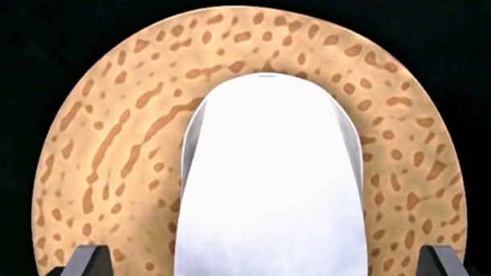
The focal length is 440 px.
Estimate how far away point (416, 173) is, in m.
0.153
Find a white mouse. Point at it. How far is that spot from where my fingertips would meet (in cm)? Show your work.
Where the fingertips would meet: at (264, 256), depth: about 12.5 cm
White mouse: at (270, 188), depth: about 11.9 cm
Ahead = object depth - fingertip depth = 11.9 - 12.5 = -0.6 cm
Right of the fingertips: about 0.2 cm
Down from the fingertips: about -2.1 cm
Distance = sqrt(ahead^2 + right^2 + down^2) = sqrt((-0.6)^2 + 0.2^2 + (-2.1)^2) = 2.2 cm
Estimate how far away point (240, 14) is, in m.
0.150
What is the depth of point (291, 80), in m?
0.142
